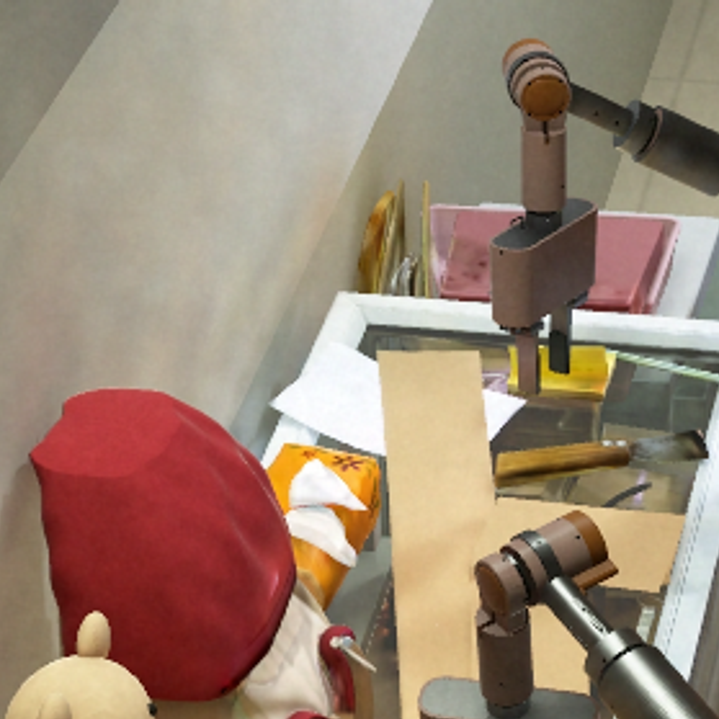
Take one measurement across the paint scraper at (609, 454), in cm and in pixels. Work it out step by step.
Actual size ≈ 22.2 cm
Edge pixels: (495, 471), (705, 440)
Size in the image = √((705 − 495)² + (471 − 440)²) = 212 px
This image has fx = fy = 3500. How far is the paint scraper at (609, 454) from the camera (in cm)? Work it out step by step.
Distance from the camera = focal length × actual size ÷ size in the image = 3500 × 22.2 ÷ 212 = 366.5 cm
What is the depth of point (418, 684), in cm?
321.0
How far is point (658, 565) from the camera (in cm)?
335.4
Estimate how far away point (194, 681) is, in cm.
286.8
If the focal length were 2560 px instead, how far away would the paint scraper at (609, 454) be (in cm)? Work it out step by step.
Distance from the camera = focal length × actual size ÷ size in the image = 2560 × 22.2 ÷ 212 = 268.1 cm
